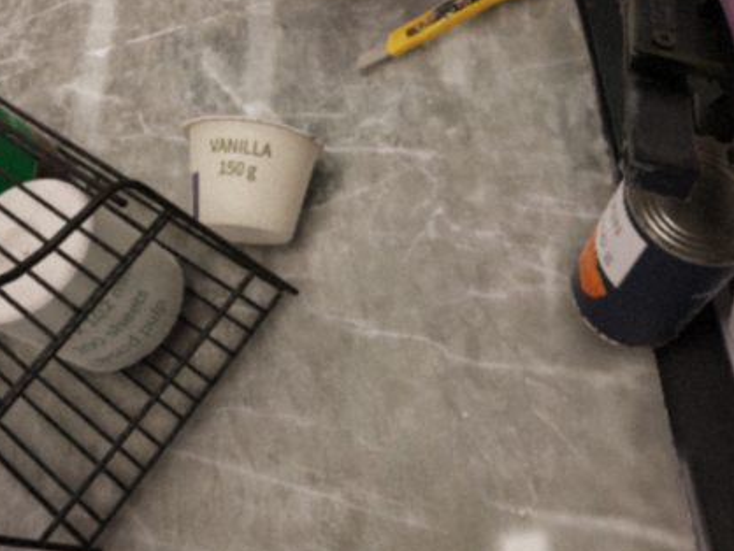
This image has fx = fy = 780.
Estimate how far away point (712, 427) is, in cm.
43.1
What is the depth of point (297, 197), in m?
0.519
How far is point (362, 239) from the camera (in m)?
0.533
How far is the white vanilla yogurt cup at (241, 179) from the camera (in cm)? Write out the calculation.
True size ~ 7.4 cm
Edges: (191, 179), (308, 179)
Apparent size = 308 - 191 = 117 px
Distance from the camera = focal length * true size / apparent size = 780 * 7.4 / 117 = 49.3 cm
